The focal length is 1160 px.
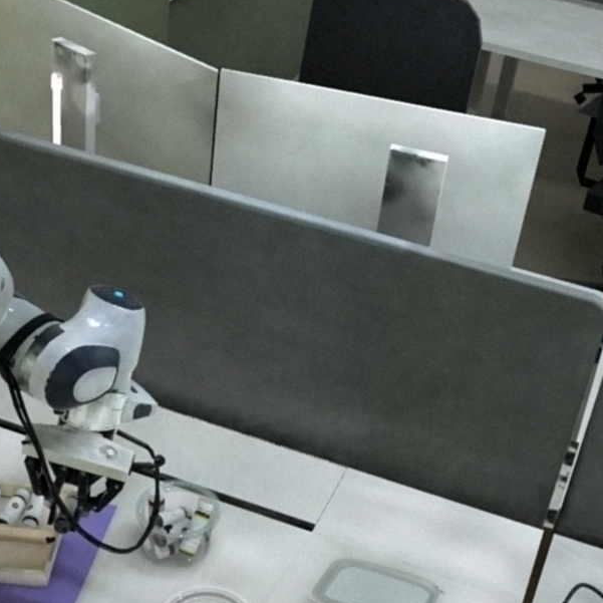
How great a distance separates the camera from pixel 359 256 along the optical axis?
5.688 feet

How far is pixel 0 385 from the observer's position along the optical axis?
197.3 centimetres

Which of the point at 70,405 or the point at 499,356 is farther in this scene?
the point at 499,356

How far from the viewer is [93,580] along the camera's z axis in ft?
5.30

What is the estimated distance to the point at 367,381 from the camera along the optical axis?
183.4cm

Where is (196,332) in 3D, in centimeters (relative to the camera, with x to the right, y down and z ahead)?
(-17.3, 5.2, 191.1)

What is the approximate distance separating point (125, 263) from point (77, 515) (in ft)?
1.59

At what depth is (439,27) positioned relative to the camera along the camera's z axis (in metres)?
2.91

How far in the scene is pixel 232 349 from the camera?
6.236ft

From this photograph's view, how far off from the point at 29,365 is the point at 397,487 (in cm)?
72.3

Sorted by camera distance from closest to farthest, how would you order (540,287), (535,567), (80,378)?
(80,378)
(540,287)
(535,567)

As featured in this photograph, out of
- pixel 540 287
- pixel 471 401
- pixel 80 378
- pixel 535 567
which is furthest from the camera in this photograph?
pixel 535 567

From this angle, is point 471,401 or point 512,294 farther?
point 471,401

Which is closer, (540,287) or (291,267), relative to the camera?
(540,287)

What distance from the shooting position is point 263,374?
190.2 centimetres

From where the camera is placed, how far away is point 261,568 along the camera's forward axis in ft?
5.48

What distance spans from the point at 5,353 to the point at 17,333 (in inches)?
1.08

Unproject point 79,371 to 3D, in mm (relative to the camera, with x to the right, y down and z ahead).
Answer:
(-259, 82, 1360)

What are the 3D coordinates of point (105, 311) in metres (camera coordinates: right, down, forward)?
(-0.236, 0.013, 1.409)

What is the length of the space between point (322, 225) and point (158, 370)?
43.6cm

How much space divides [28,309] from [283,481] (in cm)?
59.5

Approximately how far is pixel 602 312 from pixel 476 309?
0.18 metres

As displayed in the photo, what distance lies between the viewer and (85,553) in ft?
5.43
